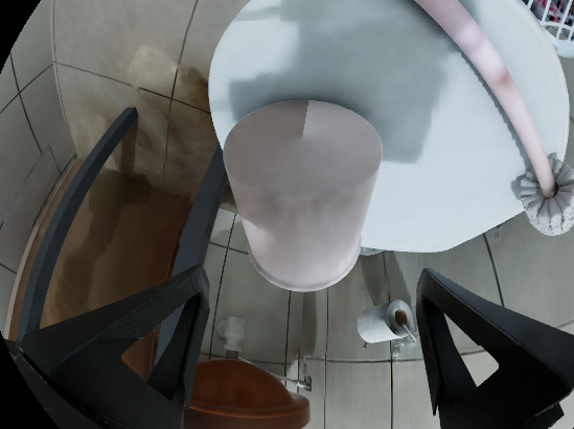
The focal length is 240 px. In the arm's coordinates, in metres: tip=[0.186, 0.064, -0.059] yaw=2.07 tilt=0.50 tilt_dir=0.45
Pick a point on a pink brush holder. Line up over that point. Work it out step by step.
Pink brush holder: at (280, 170)
Where the gripper would land: (313, 216)
Gap right in the image ≈ -0.017 m
Gap up in the image ≈ 0.014 m
Image right, in the arm's axes = (cos(yaw), sin(yaw)) = (cos(2.07), sin(2.07)) = (-0.479, 0.878)
Image up, in the arm's axes = (-sin(yaw), cos(yaw)) = (-0.878, -0.479)
Move = gap right × image right + gap up × image up = -0.017 × (-0.479, 0.878) + 0.014 × (-0.878, -0.479) = (-0.004, -0.022) m
Target = tip + move = (0.186, 0.064) + (-0.004, -0.022) = (0.182, 0.042) m
Distance to move = √((-0.004)² + (-0.022)²) = 0.022 m
Lined up to begin with (within 0.02 m)? 0.022 ≥ 0.02, so no
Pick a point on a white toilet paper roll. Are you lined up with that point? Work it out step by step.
White toilet paper roll: at (385, 319)
Where the gripper would land: (313, 216)
Gap right in the image ≈ 0.152 m
Gap up in the image ≈ -0.421 m
Image right, in the arm's axes = (cos(yaw), sin(yaw)) = (cos(2.07), sin(2.07)) = (-0.479, 0.878)
Image up, in the arm's axes = (-sin(yaw), cos(yaw)) = (-0.878, -0.479)
Move = gap right × image right + gap up × image up = 0.152 × (-0.479, 0.878) + (-0.421) × (-0.878, -0.479) = (0.297, 0.335) m
Target = tip + move = (0.186, 0.064) + (0.297, 0.335) = (0.483, 0.399) m
Distance to move = √(0.297² + 0.335²) = 0.448 m
Lined up (within 0.02 m)? 0.448 ≥ 0.02, so no
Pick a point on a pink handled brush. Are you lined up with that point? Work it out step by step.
Pink handled brush: at (550, 185)
Where the gripper would land: (313, 216)
Gap right in the image ≈ 0.227 m
Gap up in the image ≈ -0.016 m (measured parallel to the ground, though from here the point appears above the landing spot)
Image right, in the arm's axes = (cos(yaw), sin(yaw)) = (cos(2.07), sin(2.07)) = (-0.479, 0.878)
Image up, in the arm's axes = (-sin(yaw), cos(yaw)) = (-0.878, -0.479)
Move = gap right × image right + gap up × image up = 0.227 × (-0.479, 0.878) + (-0.016) × (-0.878, -0.479) = (-0.095, 0.207) m
Target = tip + move = (0.186, 0.064) + (-0.095, 0.207) = (0.091, 0.271) m
Distance to move = √((-0.095)² + 0.207²) = 0.228 m
Lined up (within 0.02 m)? 0.228 ≥ 0.02, so no
